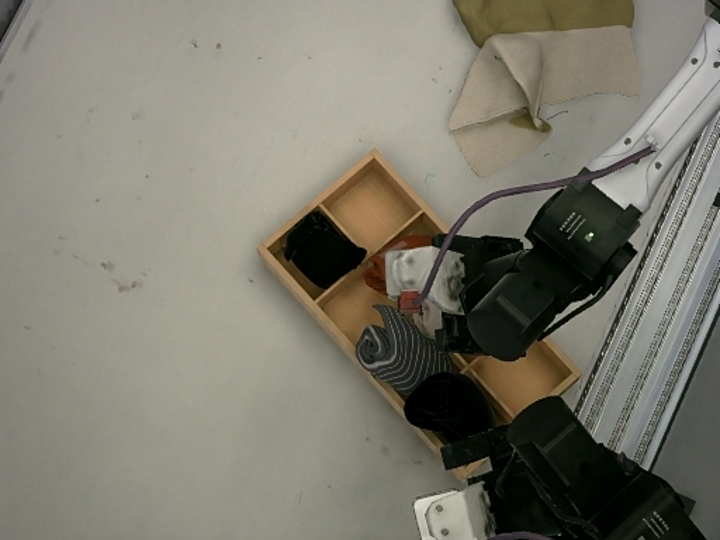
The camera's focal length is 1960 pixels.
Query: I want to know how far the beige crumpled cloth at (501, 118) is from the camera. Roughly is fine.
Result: ~2.0 m
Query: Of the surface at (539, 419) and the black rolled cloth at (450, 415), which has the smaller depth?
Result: the surface at (539, 419)
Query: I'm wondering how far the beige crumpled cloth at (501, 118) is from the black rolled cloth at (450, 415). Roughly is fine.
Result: ~0.3 m
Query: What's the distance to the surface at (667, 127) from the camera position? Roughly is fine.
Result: ~1.6 m
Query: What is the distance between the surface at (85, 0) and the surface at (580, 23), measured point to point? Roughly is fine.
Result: ~0.5 m
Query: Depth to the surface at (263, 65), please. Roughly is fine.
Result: ~2.0 m
